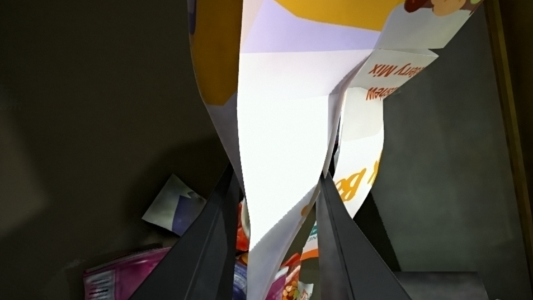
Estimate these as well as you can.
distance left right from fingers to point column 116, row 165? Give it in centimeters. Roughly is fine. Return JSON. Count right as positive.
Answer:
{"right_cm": -17}
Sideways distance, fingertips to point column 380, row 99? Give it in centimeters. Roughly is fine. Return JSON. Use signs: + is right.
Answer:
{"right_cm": 5}
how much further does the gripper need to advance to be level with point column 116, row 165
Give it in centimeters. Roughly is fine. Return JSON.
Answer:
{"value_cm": 9}
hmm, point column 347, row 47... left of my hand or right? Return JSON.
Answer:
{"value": "right"}
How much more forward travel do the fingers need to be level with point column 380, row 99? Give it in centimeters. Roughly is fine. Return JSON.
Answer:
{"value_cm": 2}
